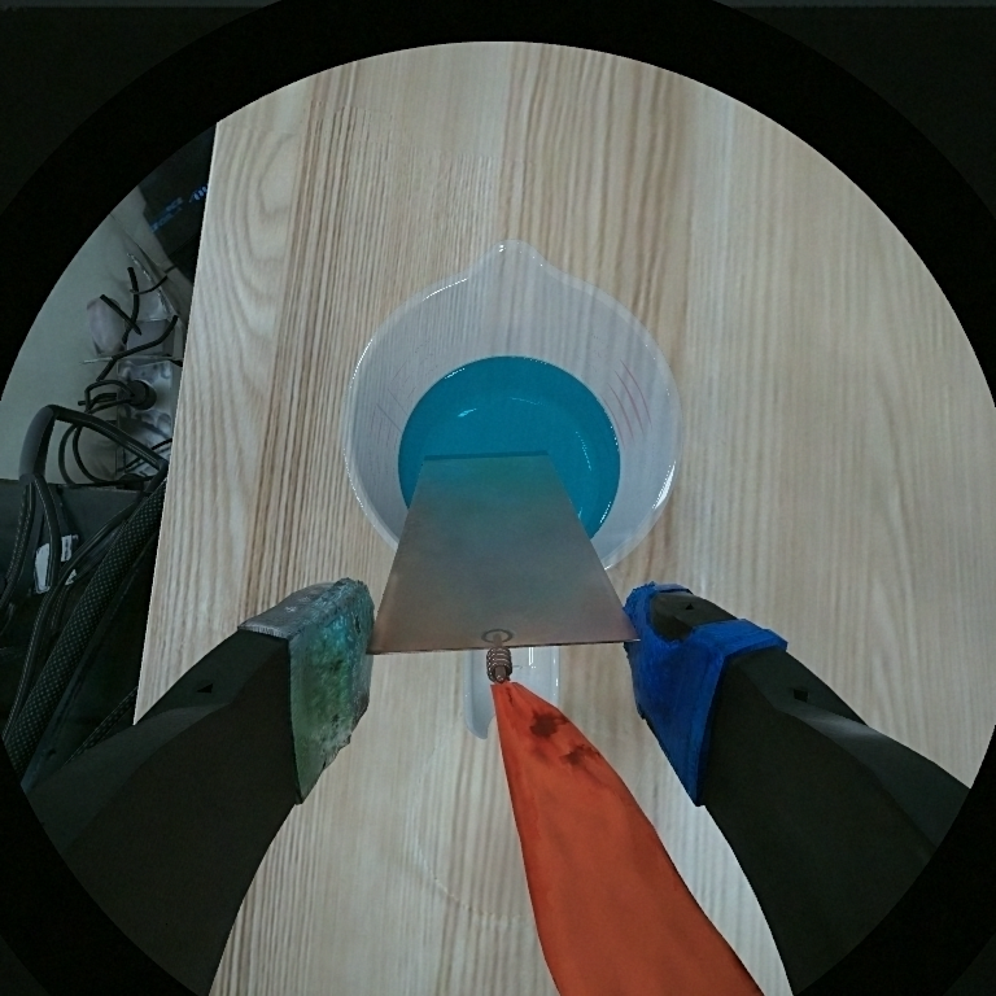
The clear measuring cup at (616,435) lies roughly 13 cm from the fingertips.
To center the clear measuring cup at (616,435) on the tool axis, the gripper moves 4 cm right and 3 cm down.
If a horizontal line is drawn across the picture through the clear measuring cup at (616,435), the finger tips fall below it.
